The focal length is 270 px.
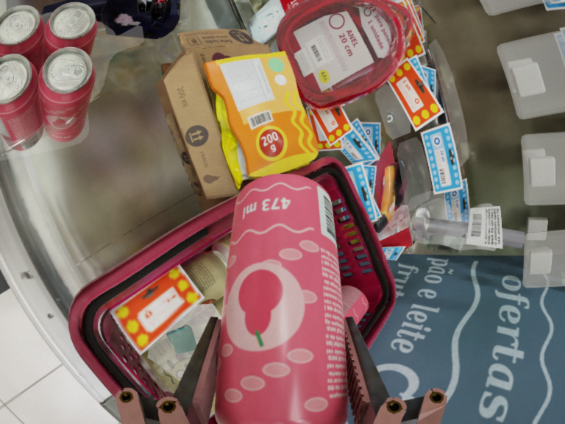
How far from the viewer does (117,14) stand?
0.944 feet

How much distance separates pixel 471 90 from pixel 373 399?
537mm

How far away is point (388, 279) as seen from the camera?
464 mm

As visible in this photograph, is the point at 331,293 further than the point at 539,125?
No

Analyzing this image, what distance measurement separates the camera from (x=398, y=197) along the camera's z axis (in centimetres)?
46.2

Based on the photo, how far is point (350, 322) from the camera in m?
0.135

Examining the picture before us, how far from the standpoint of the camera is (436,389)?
0.080 metres

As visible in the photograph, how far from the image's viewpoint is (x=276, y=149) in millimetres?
318

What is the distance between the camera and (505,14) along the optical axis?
0.899ft

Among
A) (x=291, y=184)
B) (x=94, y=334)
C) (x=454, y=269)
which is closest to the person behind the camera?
(x=291, y=184)

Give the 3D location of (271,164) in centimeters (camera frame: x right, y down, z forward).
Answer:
(-1.4, -5.6, 32.1)

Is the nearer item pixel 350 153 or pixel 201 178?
pixel 201 178

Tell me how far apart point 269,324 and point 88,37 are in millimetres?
323

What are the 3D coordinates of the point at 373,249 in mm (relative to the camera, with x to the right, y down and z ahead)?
(156, 65, 450)

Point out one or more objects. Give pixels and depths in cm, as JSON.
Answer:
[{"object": "orange snack bag", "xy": [290, 134], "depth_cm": 32.4}, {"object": "pink can", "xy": [267, 382], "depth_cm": 9.4}]

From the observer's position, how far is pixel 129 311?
0.768ft

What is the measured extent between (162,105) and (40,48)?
237 mm

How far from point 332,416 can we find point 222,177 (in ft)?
1.016
